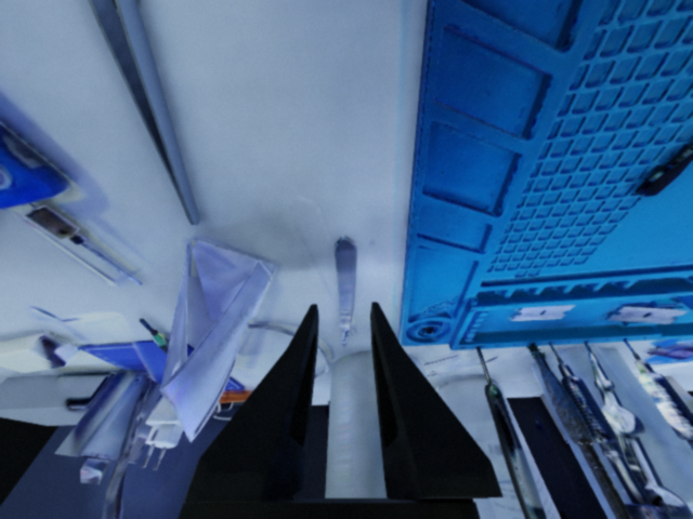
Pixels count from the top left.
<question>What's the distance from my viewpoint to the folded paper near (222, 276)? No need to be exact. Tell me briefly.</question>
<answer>It's roughly 15cm from the lens.</answer>
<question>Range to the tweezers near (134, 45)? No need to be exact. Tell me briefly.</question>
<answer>7cm or so.</answer>
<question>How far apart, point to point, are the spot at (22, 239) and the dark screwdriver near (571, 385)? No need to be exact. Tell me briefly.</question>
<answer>Roughly 37cm.</answer>
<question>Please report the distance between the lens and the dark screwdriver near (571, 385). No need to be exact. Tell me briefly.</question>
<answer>17cm or so.</answer>
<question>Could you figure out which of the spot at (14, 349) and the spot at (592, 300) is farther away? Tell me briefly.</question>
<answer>It's the spot at (14, 349).</answer>
